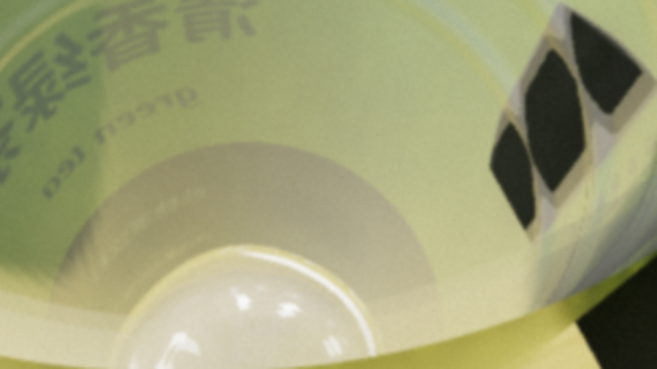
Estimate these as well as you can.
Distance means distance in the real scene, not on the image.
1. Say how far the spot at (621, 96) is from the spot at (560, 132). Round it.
1 centimetre.
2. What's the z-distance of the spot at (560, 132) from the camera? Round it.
6 centimetres.
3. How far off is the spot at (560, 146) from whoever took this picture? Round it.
6 centimetres.
